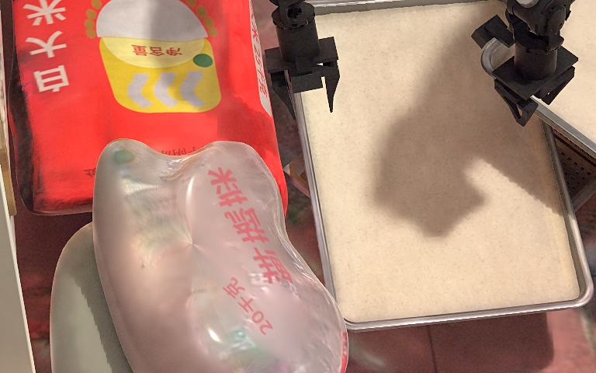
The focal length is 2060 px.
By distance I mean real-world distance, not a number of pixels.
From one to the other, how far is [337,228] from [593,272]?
440 mm

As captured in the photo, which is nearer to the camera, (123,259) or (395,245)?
(123,259)

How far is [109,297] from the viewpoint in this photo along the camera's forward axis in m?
2.816

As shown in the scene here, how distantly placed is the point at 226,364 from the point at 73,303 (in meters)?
0.298

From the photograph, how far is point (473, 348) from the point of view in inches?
123.79

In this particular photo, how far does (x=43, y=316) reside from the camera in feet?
10.340

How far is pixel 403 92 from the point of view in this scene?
10.507 feet

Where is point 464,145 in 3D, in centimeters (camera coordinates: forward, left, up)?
(315.3, -25.5, 6.2)

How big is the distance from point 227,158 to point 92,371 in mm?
350

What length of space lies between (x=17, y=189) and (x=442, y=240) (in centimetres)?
70.0

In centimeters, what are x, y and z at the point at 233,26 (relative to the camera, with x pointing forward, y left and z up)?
(321.3, 10.0, 24.9)

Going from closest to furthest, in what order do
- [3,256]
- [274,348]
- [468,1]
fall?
1. [3,256]
2. [274,348]
3. [468,1]

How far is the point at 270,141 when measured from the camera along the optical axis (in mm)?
3111

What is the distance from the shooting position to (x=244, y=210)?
2.822 m

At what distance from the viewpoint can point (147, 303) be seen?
274.3 cm

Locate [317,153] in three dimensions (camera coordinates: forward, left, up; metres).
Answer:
(3.134, -0.030, 0.050)

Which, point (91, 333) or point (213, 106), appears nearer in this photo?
point (91, 333)

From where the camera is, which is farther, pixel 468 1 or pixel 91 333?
pixel 468 1

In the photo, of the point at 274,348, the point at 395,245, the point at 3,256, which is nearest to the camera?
the point at 3,256

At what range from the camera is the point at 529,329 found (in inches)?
124.62

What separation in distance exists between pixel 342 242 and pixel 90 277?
0.399 m

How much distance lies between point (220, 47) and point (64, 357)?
60.0cm

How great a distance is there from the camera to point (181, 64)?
313.8 cm
